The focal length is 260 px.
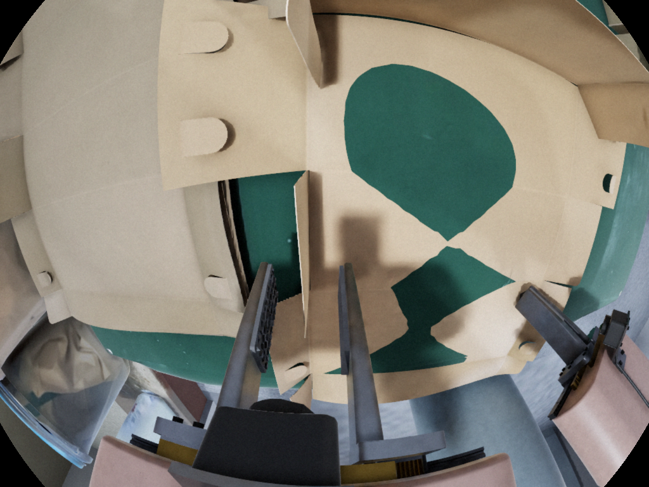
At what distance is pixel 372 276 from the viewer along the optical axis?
191 millimetres

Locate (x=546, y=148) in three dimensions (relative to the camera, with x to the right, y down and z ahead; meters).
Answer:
(0.184, -0.079, 0.144)

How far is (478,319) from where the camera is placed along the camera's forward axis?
21.3cm

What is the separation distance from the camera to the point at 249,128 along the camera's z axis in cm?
12.8

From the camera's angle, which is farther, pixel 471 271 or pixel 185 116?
pixel 471 271

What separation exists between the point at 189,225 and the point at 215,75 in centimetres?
10.7

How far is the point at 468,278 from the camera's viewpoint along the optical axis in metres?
0.19

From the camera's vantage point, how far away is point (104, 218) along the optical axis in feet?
0.55

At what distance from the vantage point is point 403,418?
77.3 centimetres

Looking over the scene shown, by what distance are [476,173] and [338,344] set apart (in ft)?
0.60

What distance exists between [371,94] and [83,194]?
0.26 metres

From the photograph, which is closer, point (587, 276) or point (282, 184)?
point (282, 184)

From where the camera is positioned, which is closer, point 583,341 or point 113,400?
point 583,341

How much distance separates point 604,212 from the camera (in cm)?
16.4

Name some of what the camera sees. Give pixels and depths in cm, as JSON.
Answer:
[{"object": "unfolded brown cardboard box", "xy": [560, 124], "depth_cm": 13.4}]

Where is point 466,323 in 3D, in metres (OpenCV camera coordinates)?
(0.138, 0.077, 0.214)

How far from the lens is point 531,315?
18.1 cm

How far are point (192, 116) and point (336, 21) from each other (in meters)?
0.11
